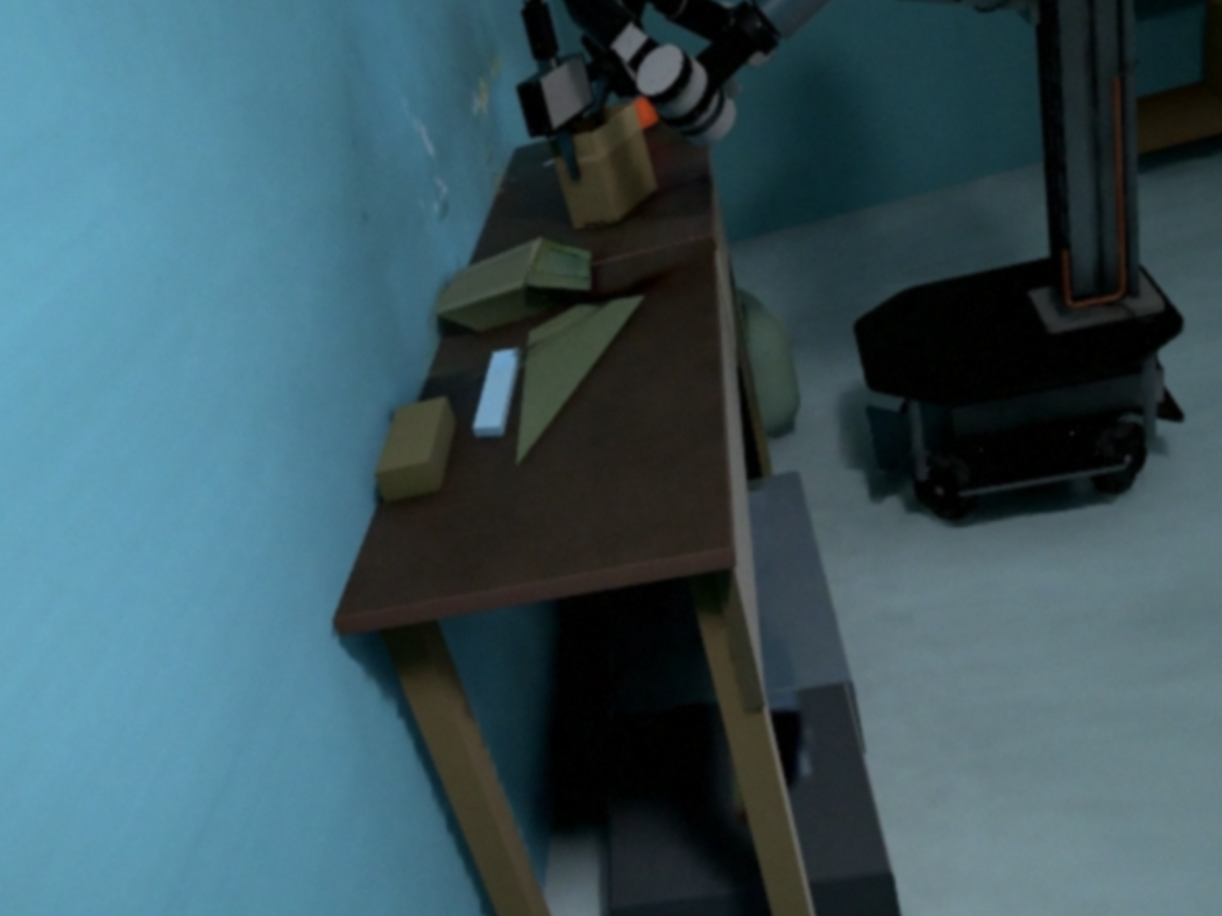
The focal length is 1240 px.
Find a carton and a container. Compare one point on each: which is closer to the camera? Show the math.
Carton: at (400, 478), depth ≈ 143.8 cm
Container: at (548, 276), depth ≈ 178.6 cm
Compare the depths: 143.8 < 178.6
Closer to the camera: carton
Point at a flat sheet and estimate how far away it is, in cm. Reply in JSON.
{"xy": [553, 369], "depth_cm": 162.5}
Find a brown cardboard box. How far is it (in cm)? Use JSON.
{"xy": [611, 191], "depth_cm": 202.0}
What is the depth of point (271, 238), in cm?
131.1
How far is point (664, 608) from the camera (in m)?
2.16
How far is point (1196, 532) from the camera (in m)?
2.15
